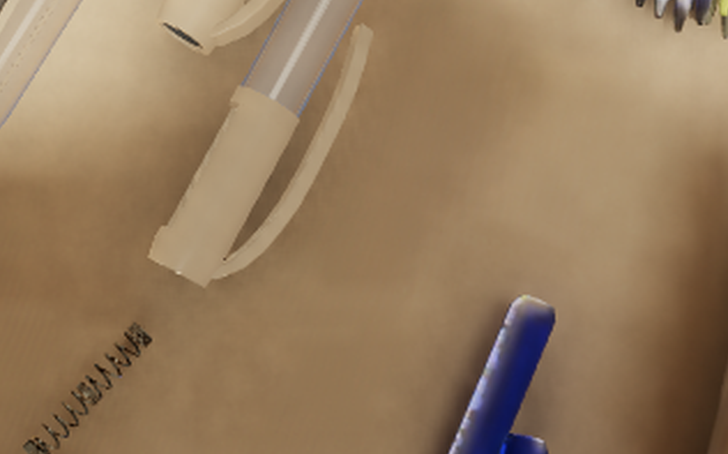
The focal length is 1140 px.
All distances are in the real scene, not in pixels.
distance from the spot at (x=125, y=178) to the spot at (x=604, y=296)? Answer in a sentence.
I get 2.9in.

Please report the distance between the lens and the spot at (x=519, y=1). Tell me briefly.
About 6.8in.

Distance, the spot at (x=692, y=425) to the spot at (x=1, y=210)? Answer in a sentence.
They're about 4.2in apart.

Where along the depth axis is the spot at (x=192, y=427), counting from the camera? Answer in a sentence.
It's about 6.4in away.

please estimate depth for the spot at (x=125, y=178)
Answer in a sentence.
I'd say 6.7in.

